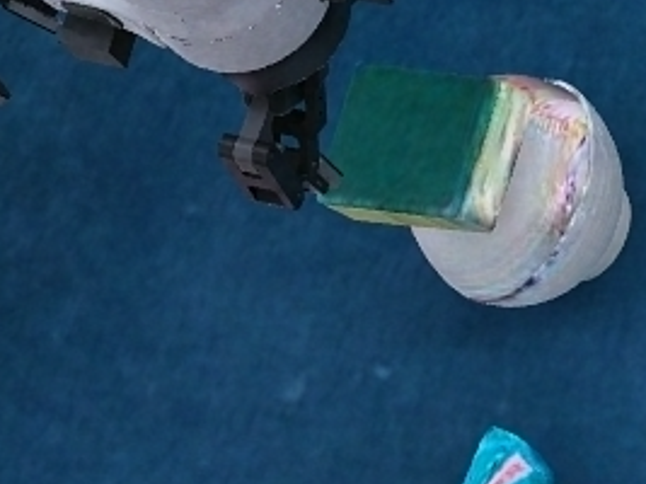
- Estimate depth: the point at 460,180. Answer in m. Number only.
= 2.54
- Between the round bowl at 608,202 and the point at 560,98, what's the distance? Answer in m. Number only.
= 0.06
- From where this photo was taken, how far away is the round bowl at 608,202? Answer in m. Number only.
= 2.60
